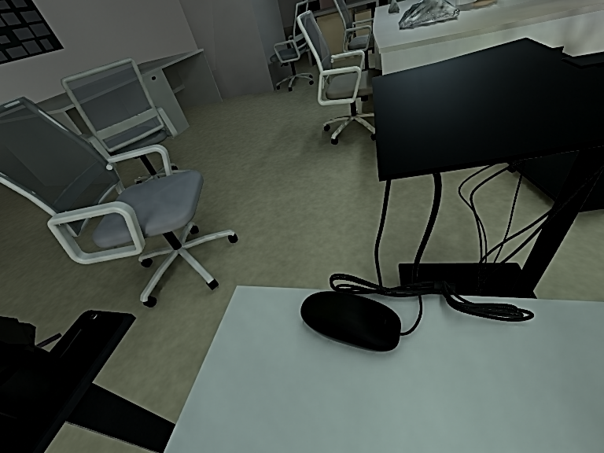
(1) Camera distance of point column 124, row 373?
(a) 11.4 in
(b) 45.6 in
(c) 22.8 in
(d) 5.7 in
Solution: (b)
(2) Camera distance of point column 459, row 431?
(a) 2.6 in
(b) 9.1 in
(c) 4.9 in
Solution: (b)
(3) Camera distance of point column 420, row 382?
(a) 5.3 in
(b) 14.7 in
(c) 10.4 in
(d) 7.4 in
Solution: (c)
